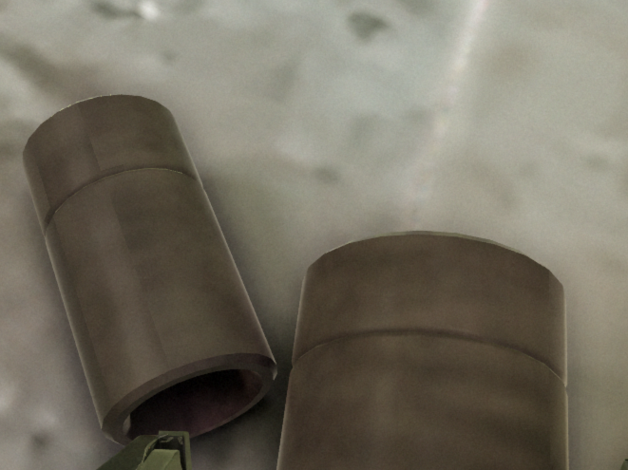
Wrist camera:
the surface at column 339, row 360/the surface at column 183, row 184 farther from lens: The surface at column 183, row 184
Euclidean the dark socket at pixel column 150, row 230–the surface at column 232, row 280: 0.012 meters
straight-line distance the surface at column 384, row 434 to the surface at column 361, row 297: 0.015 meters
camera-to-dark socket at pixel column 150, row 230 distance: 0.113 meters
the surface at column 161, row 112 depth from viewpoint: 0.127 meters
the surface at column 211, row 347 distance to camera: 0.105 meters
estimated depth of the surface at column 384, row 434: 0.089 meters
the surface at column 232, row 280 depth (from camera): 0.115 meters
